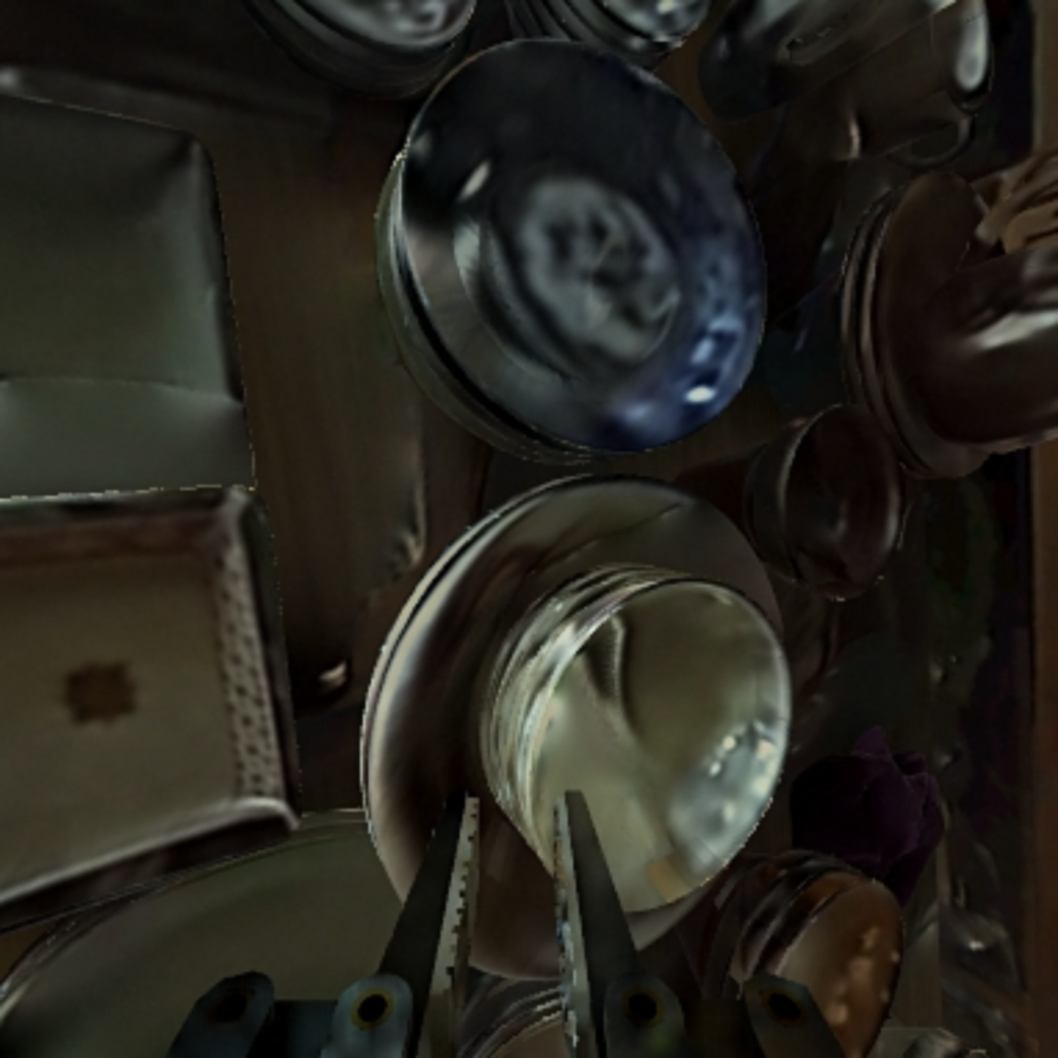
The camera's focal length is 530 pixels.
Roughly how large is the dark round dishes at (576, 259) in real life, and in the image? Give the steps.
Physical size ≈ 13.8 cm
Edges: (504, 43), (641, 453)
Apparent size = √((641 − 504)² + (453 − 43)²) = 432 px
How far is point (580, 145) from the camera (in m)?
0.192
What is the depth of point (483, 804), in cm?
20.0
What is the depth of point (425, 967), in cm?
8.7
